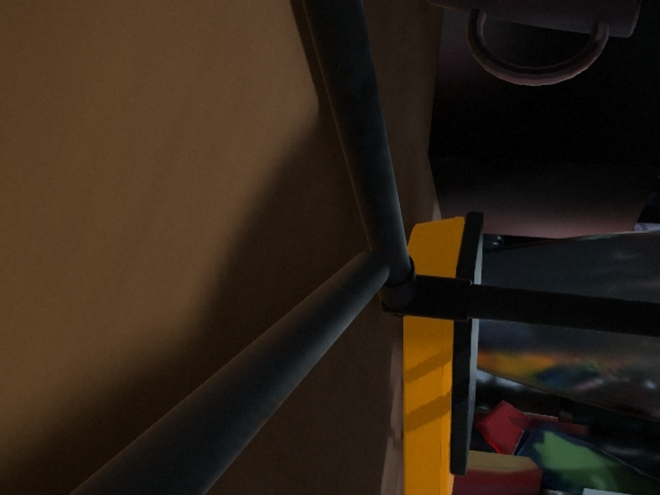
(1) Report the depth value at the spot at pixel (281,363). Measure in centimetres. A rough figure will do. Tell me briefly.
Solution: About 18 cm from the camera.
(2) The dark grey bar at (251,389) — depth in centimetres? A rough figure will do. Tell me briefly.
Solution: Around 16 cm.
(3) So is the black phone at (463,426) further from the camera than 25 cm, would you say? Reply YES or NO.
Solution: YES
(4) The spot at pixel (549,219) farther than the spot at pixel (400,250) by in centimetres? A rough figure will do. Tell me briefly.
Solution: 28 cm, approximately.
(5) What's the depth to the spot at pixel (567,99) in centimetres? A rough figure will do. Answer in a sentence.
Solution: That's 51 cm.
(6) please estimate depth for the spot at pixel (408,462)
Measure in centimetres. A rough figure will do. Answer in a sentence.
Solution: The depth is 51 cm.
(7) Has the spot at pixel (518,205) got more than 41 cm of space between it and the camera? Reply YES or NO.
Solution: YES
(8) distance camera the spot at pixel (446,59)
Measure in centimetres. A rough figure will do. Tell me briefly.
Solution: Roughly 53 cm from the viewpoint.
